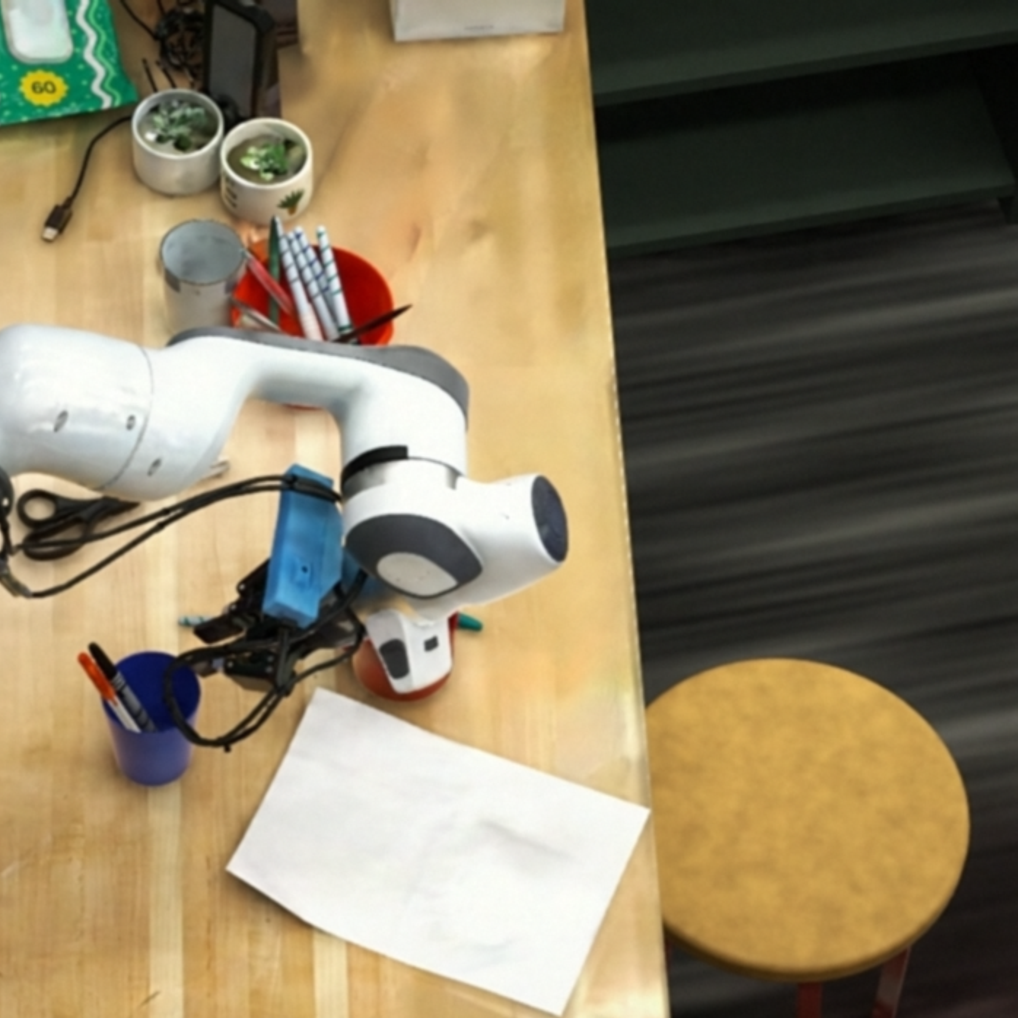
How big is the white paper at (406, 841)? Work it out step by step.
Actual size ~ 29.3 cm
Edge pixels: (268, 790), (603, 914)
Size in the image = sqrt((603 - 268)**2 + (914 - 790)**2) = 357 px
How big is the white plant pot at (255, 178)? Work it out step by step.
Actual size ~ 9.6 cm
Edge pixels: (266, 118), (266, 224)
Size in the image = 224 - 118 = 106 px
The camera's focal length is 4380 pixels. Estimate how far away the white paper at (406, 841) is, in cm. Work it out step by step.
Depth = focal length * actual size / size in the image = 4380 * 29.3 / 357 = 359.5 cm
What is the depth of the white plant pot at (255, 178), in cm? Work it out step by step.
Depth = focal length * actual size / size in the image = 4380 * 9.6 / 106 = 396.7 cm
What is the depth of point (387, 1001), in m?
3.471
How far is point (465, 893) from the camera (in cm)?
352.8
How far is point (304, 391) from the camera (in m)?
3.284
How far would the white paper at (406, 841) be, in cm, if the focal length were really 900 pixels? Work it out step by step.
Depth = focal length * actual size / size in the image = 900 * 29.3 / 357 = 73.9 cm
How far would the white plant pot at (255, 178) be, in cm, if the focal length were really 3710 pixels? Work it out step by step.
Depth = focal length * actual size / size in the image = 3710 * 9.6 / 106 = 336.0 cm
